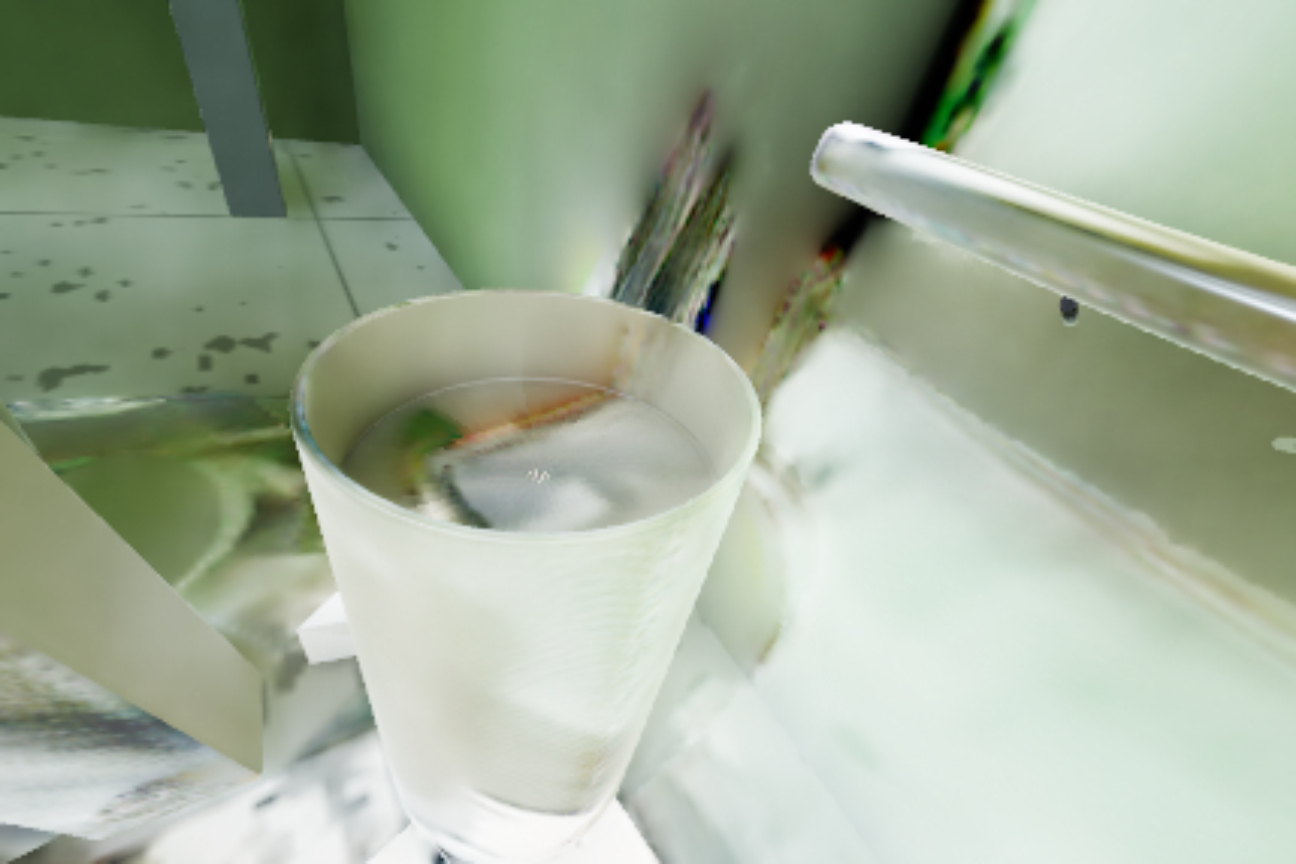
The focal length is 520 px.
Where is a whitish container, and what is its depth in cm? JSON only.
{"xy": [436, 463], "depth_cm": 11.3}
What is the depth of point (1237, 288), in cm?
6.1
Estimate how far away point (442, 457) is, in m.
0.12
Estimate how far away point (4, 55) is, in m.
0.53
